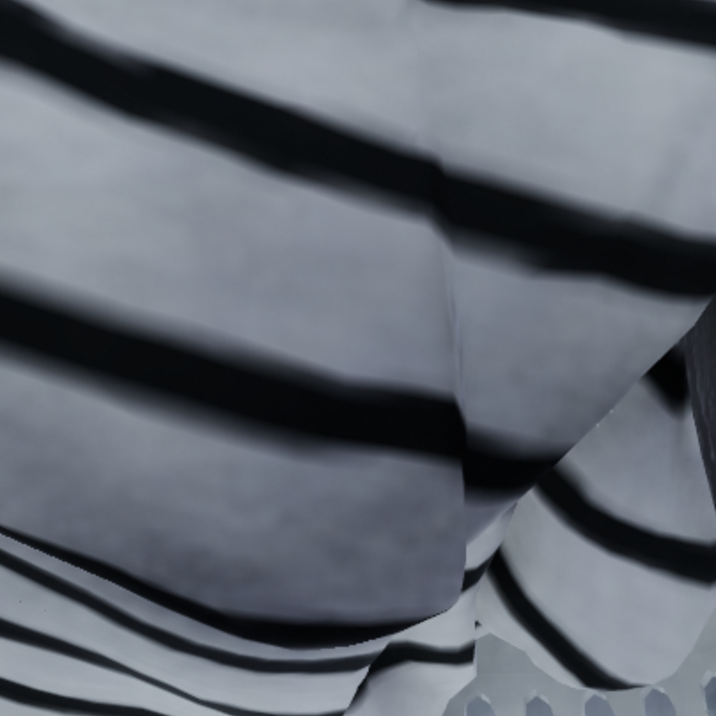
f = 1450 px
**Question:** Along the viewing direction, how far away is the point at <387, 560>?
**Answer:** 12.3cm.

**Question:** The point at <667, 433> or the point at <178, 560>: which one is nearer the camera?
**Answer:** The point at <178, 560>.

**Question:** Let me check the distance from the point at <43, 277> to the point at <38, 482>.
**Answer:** 1.6cm.

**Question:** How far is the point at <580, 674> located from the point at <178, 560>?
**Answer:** 8.5cm.

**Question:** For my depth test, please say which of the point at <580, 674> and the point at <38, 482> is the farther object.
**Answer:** The point at <580, 674>.

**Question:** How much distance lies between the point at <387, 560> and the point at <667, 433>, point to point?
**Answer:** 5.0cm.

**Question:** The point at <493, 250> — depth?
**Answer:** 11.9cm.

